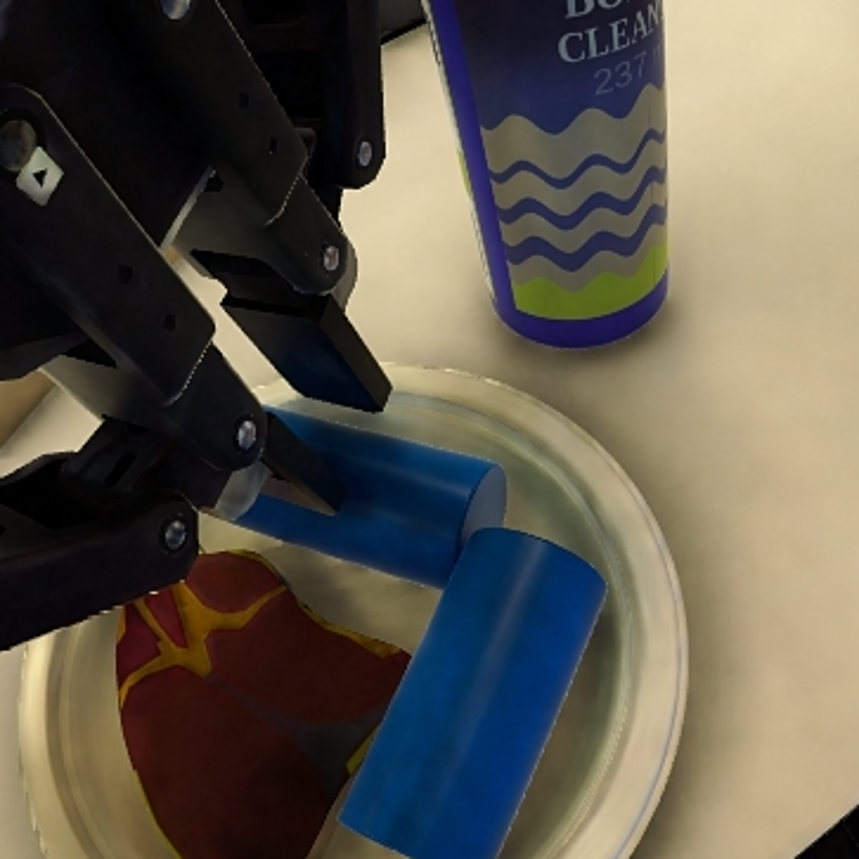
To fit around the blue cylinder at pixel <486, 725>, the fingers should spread 3 centimetres.
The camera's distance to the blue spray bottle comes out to 14 centimetres.
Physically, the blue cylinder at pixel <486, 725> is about 6 centimetres in length.
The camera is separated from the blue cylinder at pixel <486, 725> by 13 centimetres.
